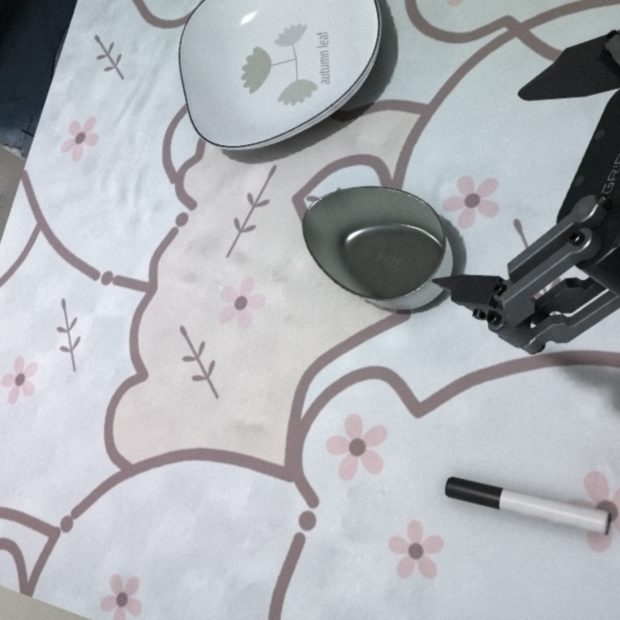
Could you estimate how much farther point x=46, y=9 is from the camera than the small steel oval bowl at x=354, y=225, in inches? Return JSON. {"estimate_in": 31.5}
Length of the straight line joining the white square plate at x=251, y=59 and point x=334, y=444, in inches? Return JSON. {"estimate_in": 14.3}
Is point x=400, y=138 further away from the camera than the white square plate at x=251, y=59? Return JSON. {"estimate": false}
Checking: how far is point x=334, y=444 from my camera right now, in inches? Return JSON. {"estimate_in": 21.2}
